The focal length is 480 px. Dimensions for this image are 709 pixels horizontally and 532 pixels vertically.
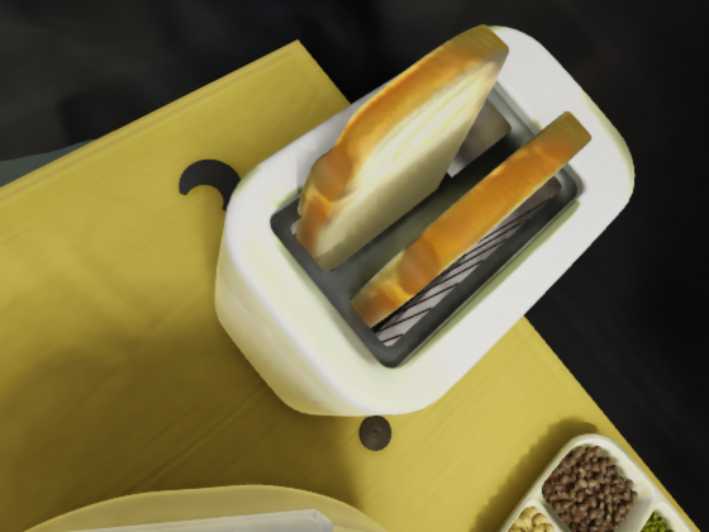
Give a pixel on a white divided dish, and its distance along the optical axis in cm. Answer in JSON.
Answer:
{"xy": [627, 465], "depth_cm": 38.2}

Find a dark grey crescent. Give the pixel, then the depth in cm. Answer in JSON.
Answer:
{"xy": [212, 169], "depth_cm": 36.6}

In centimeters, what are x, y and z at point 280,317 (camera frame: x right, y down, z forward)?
(-3.0, 2.1, 19.2)

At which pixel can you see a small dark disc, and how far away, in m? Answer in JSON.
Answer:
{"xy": [379, 433], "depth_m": 0.349}

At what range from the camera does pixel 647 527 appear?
14.80 inches

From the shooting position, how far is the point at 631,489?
0.387m

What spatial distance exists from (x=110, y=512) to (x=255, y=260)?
13.6cm

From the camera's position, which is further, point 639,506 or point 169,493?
point 639,506

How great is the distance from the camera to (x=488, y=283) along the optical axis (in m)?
0.223

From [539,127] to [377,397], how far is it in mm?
169

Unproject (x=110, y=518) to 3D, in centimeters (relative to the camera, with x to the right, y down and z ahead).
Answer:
(-10.4, 10.8, 20.2)

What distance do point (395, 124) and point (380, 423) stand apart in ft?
0.782

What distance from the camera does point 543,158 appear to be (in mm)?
187

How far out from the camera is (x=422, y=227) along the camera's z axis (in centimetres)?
22.8

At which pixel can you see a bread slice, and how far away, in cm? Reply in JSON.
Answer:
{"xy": [439, 234], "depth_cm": 17.9}

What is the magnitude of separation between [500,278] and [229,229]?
12.4 cm

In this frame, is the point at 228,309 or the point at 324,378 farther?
the point at 228,309

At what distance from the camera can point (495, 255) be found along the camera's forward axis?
0.235 metres

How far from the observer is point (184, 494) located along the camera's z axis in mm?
247

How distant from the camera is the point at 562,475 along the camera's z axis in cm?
36.8

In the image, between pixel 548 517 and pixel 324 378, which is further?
pixel 548 517
